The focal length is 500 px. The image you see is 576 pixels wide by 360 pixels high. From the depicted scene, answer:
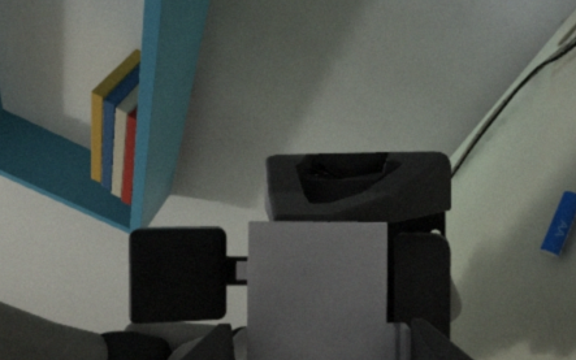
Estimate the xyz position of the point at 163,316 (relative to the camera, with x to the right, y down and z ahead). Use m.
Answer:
(-0.054, 0.060, 0.219)

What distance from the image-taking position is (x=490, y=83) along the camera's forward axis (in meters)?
0.64

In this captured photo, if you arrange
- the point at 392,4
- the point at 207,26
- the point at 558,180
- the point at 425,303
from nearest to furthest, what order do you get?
the point at 425,303 → the point at 558,180 → the point at 392,4 → the point at 207,26

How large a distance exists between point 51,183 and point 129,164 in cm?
24.5

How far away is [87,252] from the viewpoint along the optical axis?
4.354 feet

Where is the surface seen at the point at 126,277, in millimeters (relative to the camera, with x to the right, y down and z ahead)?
(-429, 263, 1357)

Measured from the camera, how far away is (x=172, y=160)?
35.95 inches

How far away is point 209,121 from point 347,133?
240 mm

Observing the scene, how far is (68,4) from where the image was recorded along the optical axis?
78.4cm

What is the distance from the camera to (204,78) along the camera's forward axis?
0.79 metres

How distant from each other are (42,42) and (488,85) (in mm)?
704

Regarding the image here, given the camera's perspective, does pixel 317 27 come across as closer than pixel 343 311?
No

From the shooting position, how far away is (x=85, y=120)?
95.8cm

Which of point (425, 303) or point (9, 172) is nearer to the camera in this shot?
point (425, 303)

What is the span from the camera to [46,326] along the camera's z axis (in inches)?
17.74

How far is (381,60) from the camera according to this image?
668 millimetres

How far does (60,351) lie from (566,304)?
1.345 feet
